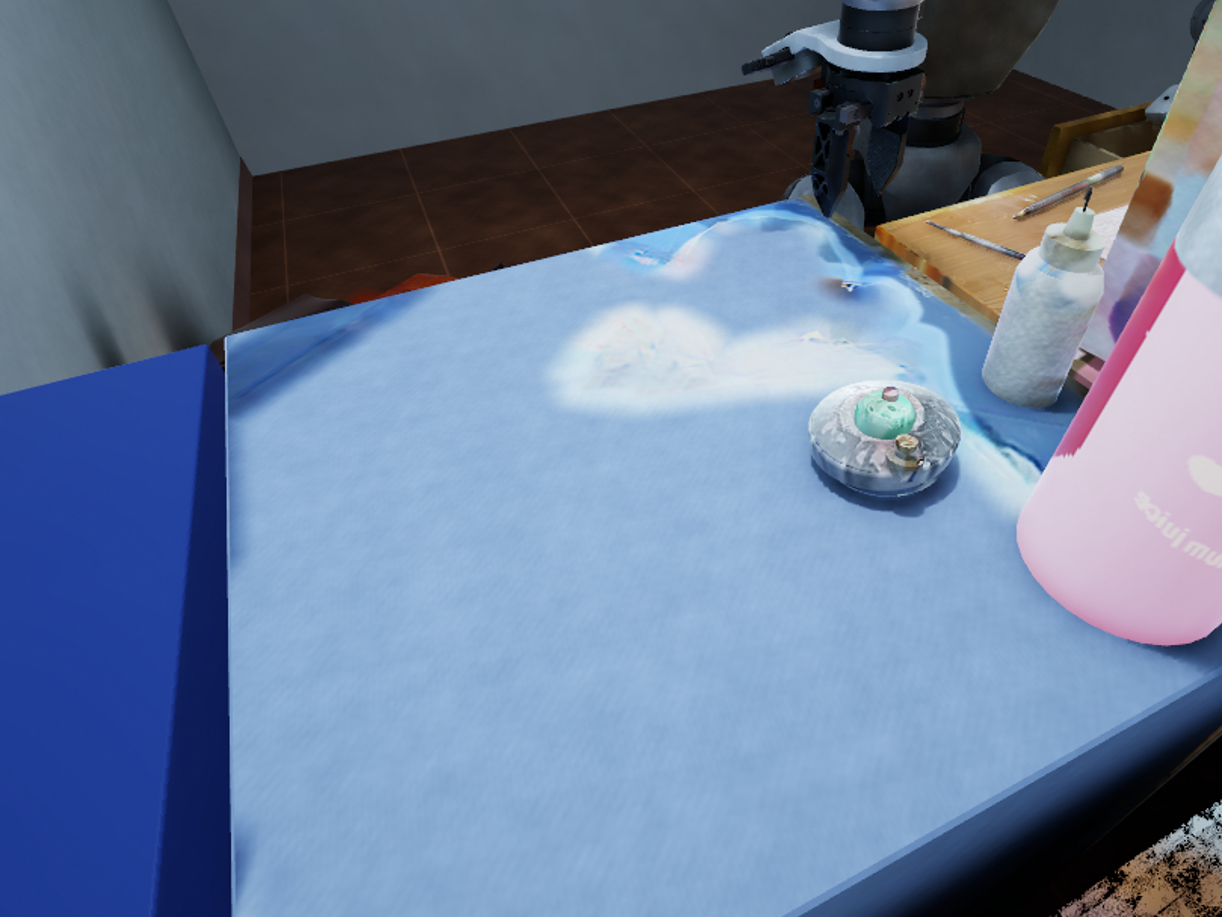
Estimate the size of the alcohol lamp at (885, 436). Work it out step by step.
Physical span: about 7.5 cm
Edge pixels: (808, 428), (958, 444)
Apparent span = sqrt((958 - 808)^2 + (444 - 428)^2) = 151 px
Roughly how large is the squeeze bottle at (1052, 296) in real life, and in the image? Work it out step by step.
Physical span: about 11.5 cm
Edge pixels: (1008, 401), (1090, 208)
Apparent span = sqrt((1090 - 1008)^2 + (401 - 208)^2) = 210 px
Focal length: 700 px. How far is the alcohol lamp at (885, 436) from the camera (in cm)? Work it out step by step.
Depth = focal length * physical span / apparent span = 700 * 7.5 / 151 = 34.8 cm
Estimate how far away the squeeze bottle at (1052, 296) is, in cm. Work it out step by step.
Depth = focal length * physical span / apparent span = 700 * 11.5 / 210 = 38.3 cm
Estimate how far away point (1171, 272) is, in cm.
24.0
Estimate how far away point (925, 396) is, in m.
0.371
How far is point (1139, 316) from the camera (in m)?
0.258
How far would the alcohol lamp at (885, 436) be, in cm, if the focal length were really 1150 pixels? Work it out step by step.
Depth = focal length * physical span / apparent span = 1150 * 7.5 / 151 = 57.1 cm
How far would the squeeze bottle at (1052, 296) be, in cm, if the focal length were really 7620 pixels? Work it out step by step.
Depth = focal length * physical span / apparent span = 7620 * 11.5 / 210 = 417.3 cm
